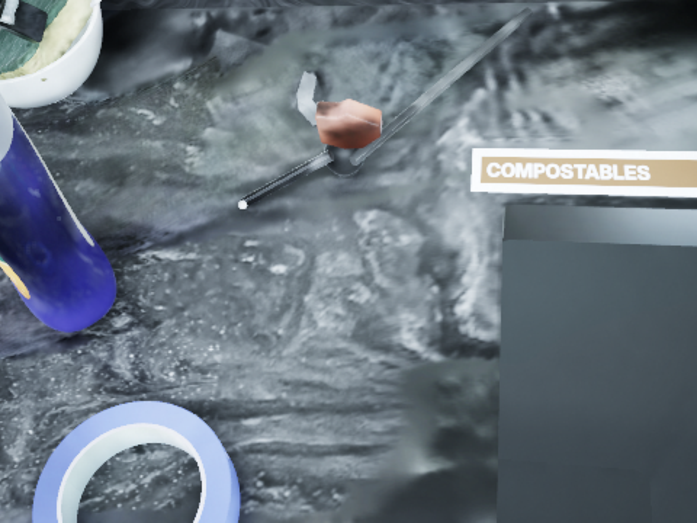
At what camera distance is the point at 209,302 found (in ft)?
1.778

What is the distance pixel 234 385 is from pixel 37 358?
12.8 cm

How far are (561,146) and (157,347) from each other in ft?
0.946

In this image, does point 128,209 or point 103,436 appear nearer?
point 103,436

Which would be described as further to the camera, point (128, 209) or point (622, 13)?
point (622, 13)

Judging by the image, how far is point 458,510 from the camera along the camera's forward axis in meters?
0.461

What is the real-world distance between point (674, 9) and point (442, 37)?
16.3cm

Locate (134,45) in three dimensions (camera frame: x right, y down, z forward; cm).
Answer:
(-16.5, -16.6, 67.0)

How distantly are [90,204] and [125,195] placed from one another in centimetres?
2.5

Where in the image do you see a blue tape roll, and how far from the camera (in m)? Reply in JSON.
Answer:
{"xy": [214, 465], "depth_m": 0.460}

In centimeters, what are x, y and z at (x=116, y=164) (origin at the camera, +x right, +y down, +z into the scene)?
(-16.2, -6.8, 60.9)

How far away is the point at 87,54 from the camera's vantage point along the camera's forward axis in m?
0.613

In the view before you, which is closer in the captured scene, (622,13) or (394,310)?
(394,310)

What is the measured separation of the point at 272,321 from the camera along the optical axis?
531 mm

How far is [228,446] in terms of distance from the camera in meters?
0.491

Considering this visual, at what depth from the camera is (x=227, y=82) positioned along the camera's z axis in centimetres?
64.0

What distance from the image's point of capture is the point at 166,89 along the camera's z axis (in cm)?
64.2

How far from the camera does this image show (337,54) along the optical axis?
2.111 feet
